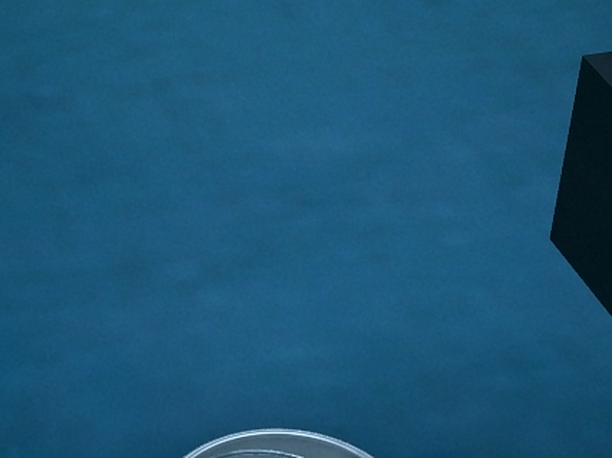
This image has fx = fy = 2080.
Input: Compute the depth of the spot at (596, 102) in camera coordinates. Answer in inches. Tell me briefly.
Output: Somewhere near 9.0in.
Input: Which is at less depth: the spot at (369, 457) or the spot at (585, 202)? Tell me briefly.
Output: The spot at (585, 202) is nearer.
Input: Not the pixel distance, the real one: how far is the spot at (555, 235) from the spot at (596, 102) (inches)? Tell me briefly.
Output: 0.8in
Input: What's the depth of the spot at (595, 153) in this frame (inches)? Tell me briefly.
Output: Roughly 9.1in from the viewpoint.
Input: What's the distance between the spot at (595, 153) and the spot at (598, 70) (inches)? Tell me briefly.
Output: The distance is about 0.4in.
Input: How far does the camera sit from the spot at (555, 235) (inches)? Tell me briefly.
Output: Estimated at 9.5in.
